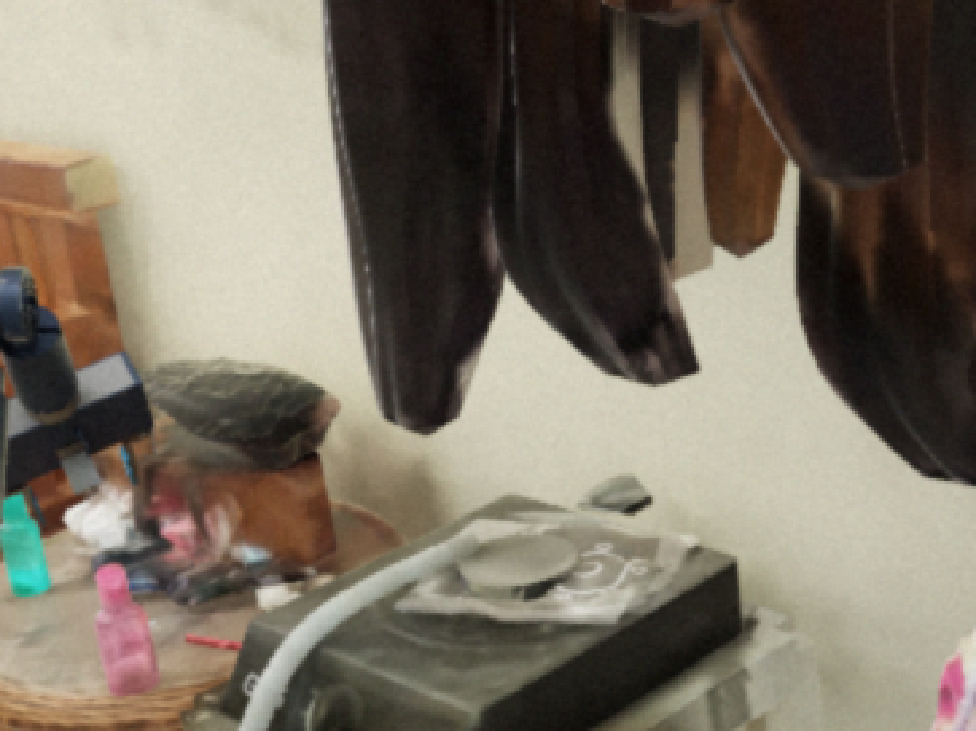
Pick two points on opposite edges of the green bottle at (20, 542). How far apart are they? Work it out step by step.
Physical size ≈ 11.1 cm
Endpoints: (11, 502), (34, 596)
Apparent size = √((34 − 11)² + (596 − 502)²) = 97 px
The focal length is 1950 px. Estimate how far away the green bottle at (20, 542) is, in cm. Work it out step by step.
Distance from the camera = focal length × physical size / apparent size = 1950 × 11.1 / 97 = 223.1 cm
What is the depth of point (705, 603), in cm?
172.5
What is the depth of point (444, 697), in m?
1.580
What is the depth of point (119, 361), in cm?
179.7
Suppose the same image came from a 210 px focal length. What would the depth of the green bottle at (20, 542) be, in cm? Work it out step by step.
Distance from the camera = focal length × physical size / apparent size = 210 × 11.1 / 97 = 24.0 cm
